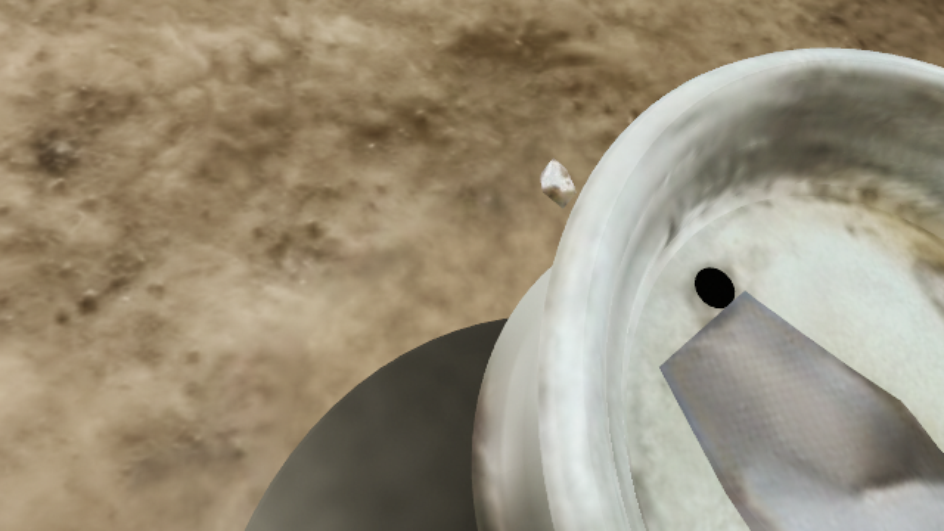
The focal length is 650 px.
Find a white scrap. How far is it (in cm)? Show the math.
Location: (558, 183)
Endpoints: (543, 171), (573, 196)
Size in pixels = sqrt((573 - 543)^2 + (196 - 171)^2) = 39 px
Actual size: about 3.2 cm
Depth = focal length * actual size / size in pixels = 650 * 3.2 / 39 = 53.3 cm
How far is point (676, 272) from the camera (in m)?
0.171
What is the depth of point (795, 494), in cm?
14.8
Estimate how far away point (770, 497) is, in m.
0.147
